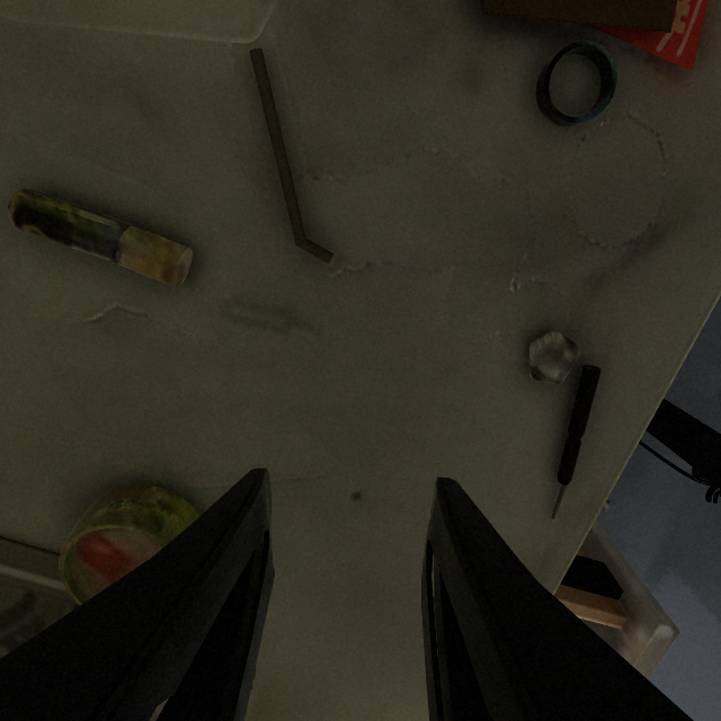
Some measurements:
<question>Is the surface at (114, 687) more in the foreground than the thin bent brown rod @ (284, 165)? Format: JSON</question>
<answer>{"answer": true}</answer>
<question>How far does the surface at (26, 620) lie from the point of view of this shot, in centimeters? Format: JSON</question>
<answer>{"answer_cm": 21.0}</answer>
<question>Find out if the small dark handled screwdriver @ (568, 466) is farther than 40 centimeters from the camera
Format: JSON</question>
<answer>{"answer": false}</answer>
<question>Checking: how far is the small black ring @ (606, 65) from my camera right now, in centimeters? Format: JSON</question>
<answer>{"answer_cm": 14.1}</answer>
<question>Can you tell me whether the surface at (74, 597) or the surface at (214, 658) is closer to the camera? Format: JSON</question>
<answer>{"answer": "surface at (214, 658)"}</answer>
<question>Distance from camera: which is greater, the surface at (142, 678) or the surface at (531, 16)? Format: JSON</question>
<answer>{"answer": "surface at (531, 16)"}</answer>
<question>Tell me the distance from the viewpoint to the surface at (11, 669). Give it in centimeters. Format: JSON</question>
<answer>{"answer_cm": 4.5}</answer>
